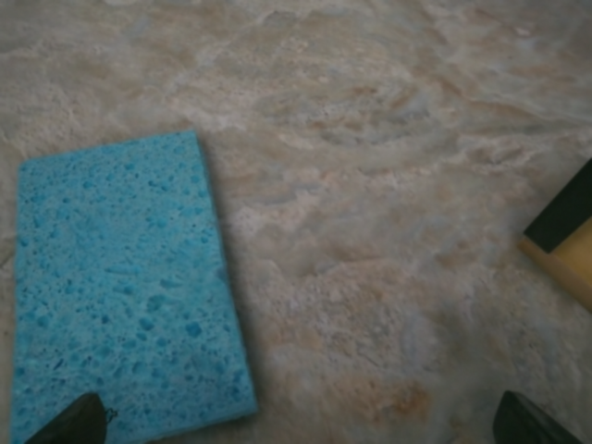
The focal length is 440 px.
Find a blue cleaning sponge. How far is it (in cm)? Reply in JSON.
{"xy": [153, 274], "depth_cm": 15.9}
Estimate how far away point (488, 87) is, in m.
0.228
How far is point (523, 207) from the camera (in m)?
0.192
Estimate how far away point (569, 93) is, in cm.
22.6
